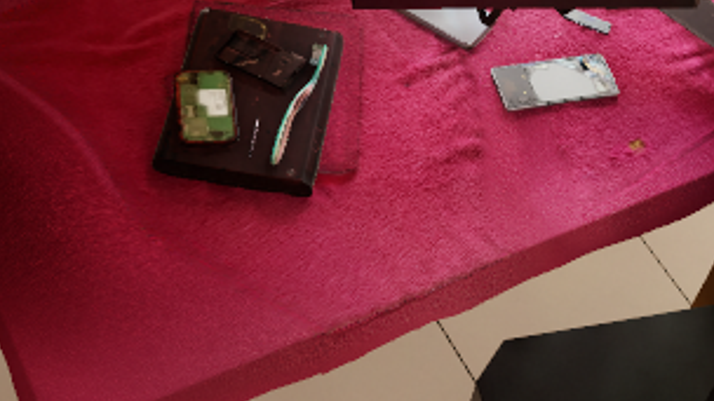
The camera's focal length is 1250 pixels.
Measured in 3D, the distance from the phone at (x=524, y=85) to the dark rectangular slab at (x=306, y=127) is 0.3 metres.
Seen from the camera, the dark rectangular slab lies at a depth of 1.5 metres.
